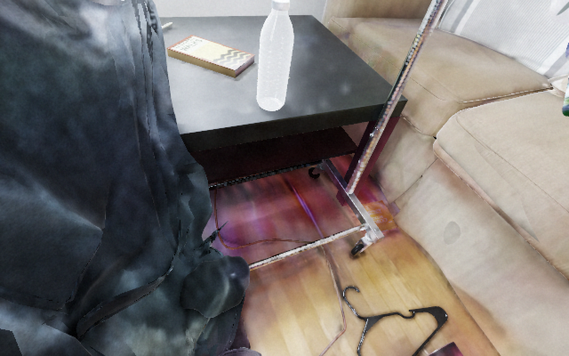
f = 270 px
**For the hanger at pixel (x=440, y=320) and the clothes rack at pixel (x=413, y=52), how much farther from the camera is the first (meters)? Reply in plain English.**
The distance from the camera to the hanger at pixel (x=440, y=320) minus the distance to the clothes rack at pixel (x=413, y=52) comes out to 0.232 meters.

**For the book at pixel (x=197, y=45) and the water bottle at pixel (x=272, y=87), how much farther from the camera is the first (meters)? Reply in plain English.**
The distance from the camera to the book at pixel (x=197, y=45) minus the distance to the water bottle at pixel (x=272, y=87) comes out to 0.158 meters.

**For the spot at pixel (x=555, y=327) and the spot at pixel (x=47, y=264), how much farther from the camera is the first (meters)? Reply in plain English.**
The distance from the camera to the spot at pixel (x=555, y=327) minus the distance to the spot at pixel (x=47, y=264) comes out to 0.316 meters.

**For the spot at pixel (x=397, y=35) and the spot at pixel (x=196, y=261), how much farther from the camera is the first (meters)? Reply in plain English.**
The distance from the camera to the spot at pixel (x=397, y=35) minus the distance to the spot at pixel (x=196, y=261) comes out to 0.242 meters.

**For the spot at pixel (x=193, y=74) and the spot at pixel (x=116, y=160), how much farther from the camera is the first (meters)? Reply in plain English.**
The distance from the camera to the spot at pixel (x=193, y=74) minus the distance to the spot at pixel (x=116, y=160) comes out to 0.212 meters.

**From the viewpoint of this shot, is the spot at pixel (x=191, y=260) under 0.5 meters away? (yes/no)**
No

